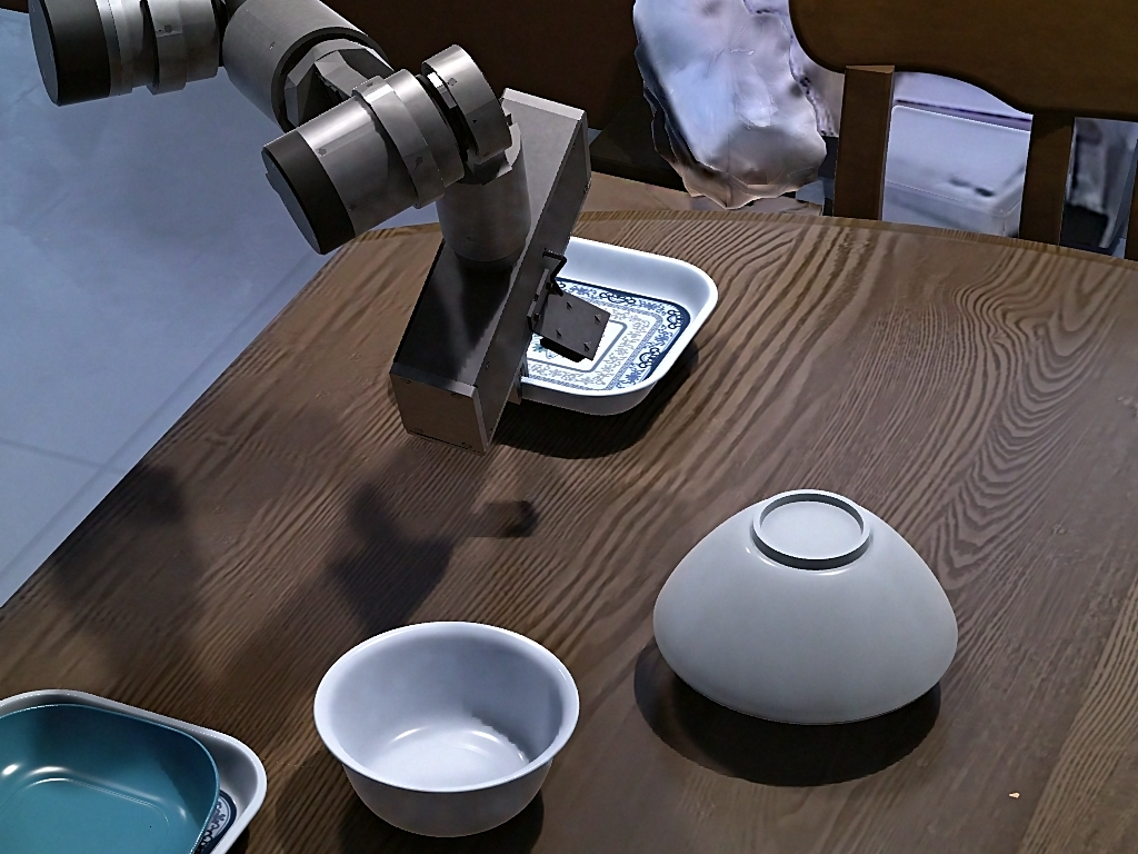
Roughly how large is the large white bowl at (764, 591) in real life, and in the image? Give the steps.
Actual size ≈ 12.0 cm
Edge pixels: (713, 530), (893, 710)
Size in pixels = √((893 - 713)² + (710 - 530)²) = 255 px
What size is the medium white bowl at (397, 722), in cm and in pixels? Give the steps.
Actual size ≈ 11.3 cm
Edge pixels: (352, 786), (551, 653)
Size in pixels = √((551 - 352)² + (786 - 653)²) = 239 px
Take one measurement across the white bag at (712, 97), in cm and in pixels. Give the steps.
Actual size ≈ 15.8 cm
Edge pixels: (652, 111), (794, 80)
Size in pixels = √((794 - 652)² + (111 - 80)²) = 145 px
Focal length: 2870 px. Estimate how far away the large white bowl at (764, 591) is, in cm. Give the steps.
Distance from the camera = focal length × actual size / size in pixels = 2870 × 12.0 / 255 = 135.1 cm
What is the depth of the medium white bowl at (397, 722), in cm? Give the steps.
Distance from the camera = focal length × actual size / size in pixels = 2870 × 11.3 / 239 = 135.7 cm
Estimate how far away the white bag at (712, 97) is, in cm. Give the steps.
Distance from the camera = focal length × actual size / size in pixels = 2870 × 15.8 / 145 = 312.7 cm
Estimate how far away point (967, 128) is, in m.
3.020
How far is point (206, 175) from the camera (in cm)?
327.2
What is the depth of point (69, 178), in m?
3.264
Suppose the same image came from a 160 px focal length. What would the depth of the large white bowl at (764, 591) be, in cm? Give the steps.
Distance from the camera = focal length × actual size / size in pixels = 160 × 12.0 / 255 = 7.5 cm
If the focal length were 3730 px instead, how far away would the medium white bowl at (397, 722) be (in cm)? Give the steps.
Distance from the camera = focal length × actual size / size in pixels = 3730 × 11.3 / 239 = 176.4 cm
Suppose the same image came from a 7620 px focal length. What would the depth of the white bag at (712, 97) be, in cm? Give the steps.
Distance from the camera = focal length × actual size / size in pixels = 7620 × 15.8 / 145 = 830.3 cm
